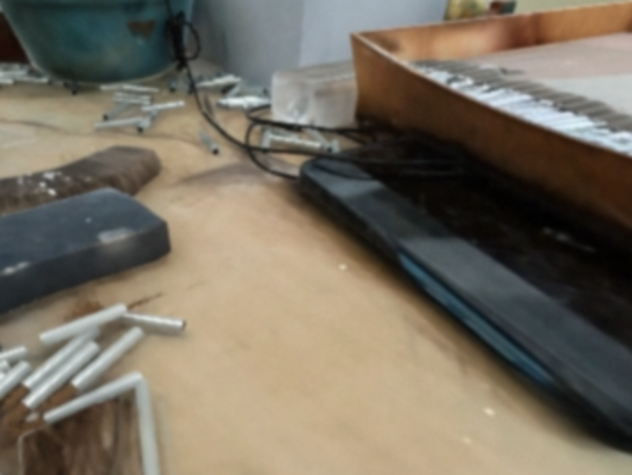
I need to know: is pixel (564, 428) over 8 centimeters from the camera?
yes

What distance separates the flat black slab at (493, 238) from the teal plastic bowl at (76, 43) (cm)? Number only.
31.7

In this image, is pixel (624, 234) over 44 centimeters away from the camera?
no

